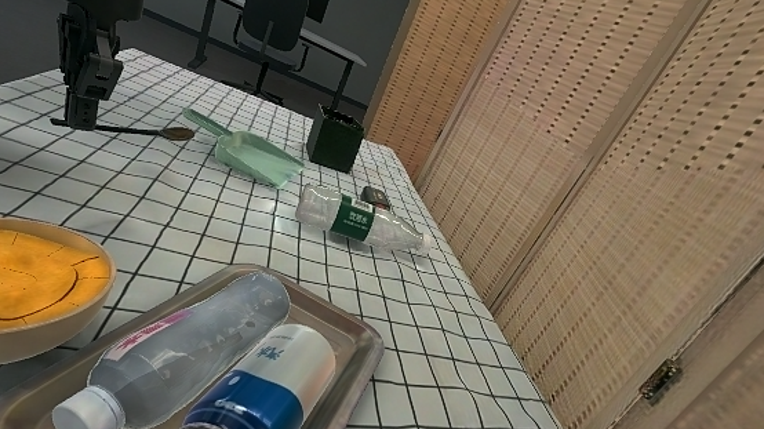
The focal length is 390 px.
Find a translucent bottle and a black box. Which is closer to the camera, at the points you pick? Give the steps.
Translucent bottle: at (219, 335), depth ≈ 28.0 cm
Black box: at (339, 135), depth ≈ 80.5 cm
Depths: 28.0 < 80.5
Answer: translucent bottle
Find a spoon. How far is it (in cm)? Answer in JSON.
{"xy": [178, 134], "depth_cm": 50.5}
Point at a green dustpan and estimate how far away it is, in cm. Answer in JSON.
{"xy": [272, 157], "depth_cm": 73.2}
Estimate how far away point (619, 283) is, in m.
0.541
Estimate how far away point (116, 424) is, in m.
0.225
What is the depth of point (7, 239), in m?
0.276
